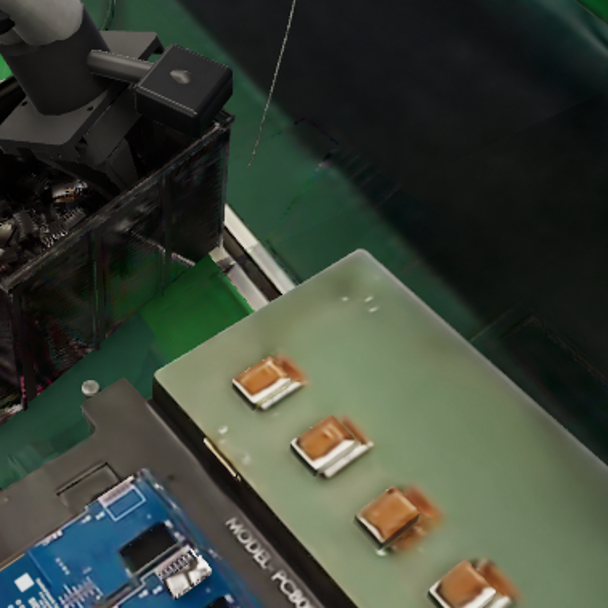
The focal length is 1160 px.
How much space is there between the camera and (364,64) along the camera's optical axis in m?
0.974

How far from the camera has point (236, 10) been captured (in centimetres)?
100.5

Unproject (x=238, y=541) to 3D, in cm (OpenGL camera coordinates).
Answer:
(-3.1, -11.1, -55.8)

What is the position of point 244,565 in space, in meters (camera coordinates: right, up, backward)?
(-0.028, -0.120, -0.552)

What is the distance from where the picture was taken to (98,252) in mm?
687

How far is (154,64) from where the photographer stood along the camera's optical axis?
0.628m

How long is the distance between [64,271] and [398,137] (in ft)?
1.153

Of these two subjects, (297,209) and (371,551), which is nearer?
(371,551)

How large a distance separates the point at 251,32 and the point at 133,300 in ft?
1.089

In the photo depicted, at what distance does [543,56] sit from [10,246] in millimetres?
511

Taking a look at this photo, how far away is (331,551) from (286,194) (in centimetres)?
38.8

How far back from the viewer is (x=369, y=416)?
582 millimetres

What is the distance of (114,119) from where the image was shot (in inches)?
26.42

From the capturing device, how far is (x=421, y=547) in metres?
0.542

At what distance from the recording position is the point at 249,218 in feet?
2.800
